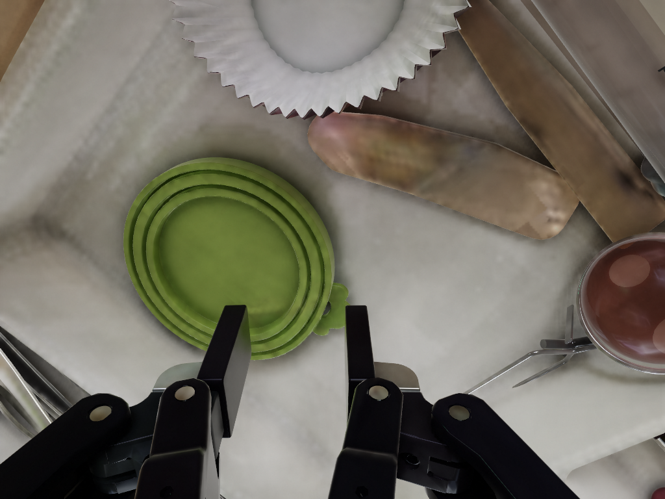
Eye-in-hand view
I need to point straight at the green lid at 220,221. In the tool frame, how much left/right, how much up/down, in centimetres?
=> 3.5 centimetres left / 1.8 centimetres up
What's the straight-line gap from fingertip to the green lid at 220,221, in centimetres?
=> around 6.4 centimetres
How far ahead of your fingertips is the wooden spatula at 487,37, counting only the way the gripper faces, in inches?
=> around 1.3 inches
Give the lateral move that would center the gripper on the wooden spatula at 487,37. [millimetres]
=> 62 millimetres right
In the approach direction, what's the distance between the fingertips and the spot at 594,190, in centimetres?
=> around 2.5 centimetres
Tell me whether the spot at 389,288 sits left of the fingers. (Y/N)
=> N
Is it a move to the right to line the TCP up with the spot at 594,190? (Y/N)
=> Y
